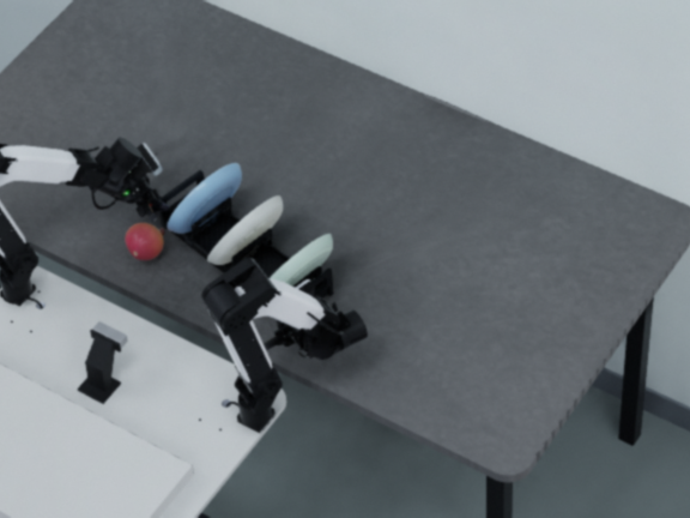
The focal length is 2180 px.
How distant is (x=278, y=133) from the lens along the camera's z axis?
4.716 meters

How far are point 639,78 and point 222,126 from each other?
938 millimetres

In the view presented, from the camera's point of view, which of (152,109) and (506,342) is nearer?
(506,342)

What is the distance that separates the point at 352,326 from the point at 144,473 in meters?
0.483

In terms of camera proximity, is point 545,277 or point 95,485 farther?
point 545,277

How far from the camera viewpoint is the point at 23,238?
433.4cm

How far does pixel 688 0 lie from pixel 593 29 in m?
0.257

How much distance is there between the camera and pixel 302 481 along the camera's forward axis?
198.26 inches

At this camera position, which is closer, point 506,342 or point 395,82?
point 506,342

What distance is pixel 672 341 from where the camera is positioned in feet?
16.027

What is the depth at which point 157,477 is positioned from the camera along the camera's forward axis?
4115 mm

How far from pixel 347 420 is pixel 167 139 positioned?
33.79 inches

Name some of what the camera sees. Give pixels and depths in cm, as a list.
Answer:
- green plate [298,265]: 425.4 cm
- blue plate [217,187]: 439.6 cm
- pomegranate [149,248]: 445.5 cm
- white plate [250,222]: 432.3 cm

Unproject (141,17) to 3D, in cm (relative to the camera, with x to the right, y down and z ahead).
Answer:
(-46.3, -55.0, 497.1)

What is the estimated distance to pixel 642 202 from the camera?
14.892 ft

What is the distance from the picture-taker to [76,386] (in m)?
4.305

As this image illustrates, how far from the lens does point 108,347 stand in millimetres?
4234

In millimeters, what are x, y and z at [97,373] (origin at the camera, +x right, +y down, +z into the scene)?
(-483, 223, 4254)
